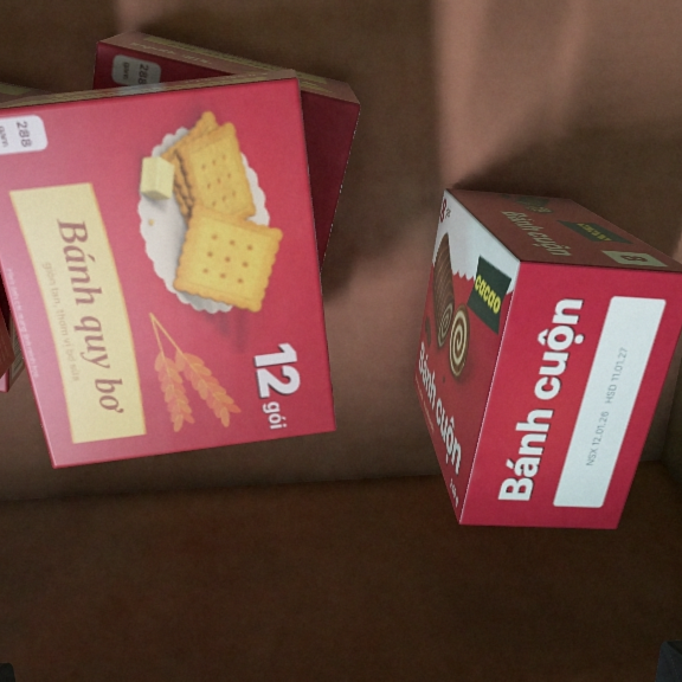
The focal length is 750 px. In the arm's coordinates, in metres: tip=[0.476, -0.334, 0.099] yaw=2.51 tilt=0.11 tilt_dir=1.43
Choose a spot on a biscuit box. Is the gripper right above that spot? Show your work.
Biscuit box: at (213, 226)
Where the gripper would land: (306, 320)
Gap right in the image ≈ -0.026 m
Gap up in the image ≈ 0.031 m
Image right, in the arm's axes = (cos(yaw), sin(yaw)) = (cos(2.51), sin(2.51)) = (-0.807, 0.590)
Image up, in the arm's axes = (-sin(yaw), cos(yaw)) = (-0.590, -0.807)
Move = gap right · image right + gap up · image up = -0.026 · (-0.807, 0.590) + 0.031 · (-0.590, -0.807) = (0.003, -0.040) m
Goal = tip + move = (0.476, -0.334) + (0.003, -0.040) = (0.479, -0.374) m
Length of the move = √(0.003² + (-0.040)²) = 0.040 m
Lined up (within 0.02 m)? 0.040 ≥ 0.02, so no
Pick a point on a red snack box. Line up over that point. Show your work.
Red snack box: at (572, 358)
Where the gripper would land: (306, 320)
Gap right in the image ≈ 0.085 m
Gap up in the image ≈ -0.017 m
Image right, in the arm's axes = (cos(yaw), sin(yaw)) = (cos(2.51), sin(2.51)) = (-0.807, 0.590)
Image up, in the arm's axes = (-sin(yaw), cos(yaw)) = (-0.590, -0.807)
Move = gap right · image right + gap up · image up = 0.085 · (-0.807, 0.590) + (-0.017) · (-0.590, -0.807) = (-0.059, 0.064) m
Goal = tip + move = (0.476, -0.334) + (-0.059, 0.064) = (0.417, -0.270) m
Length of the move = √((-0.059)² + 0.064²) = 0.087 m
Lined up already (within 0.02 m)? 0.087 ≥ 0.02, so no
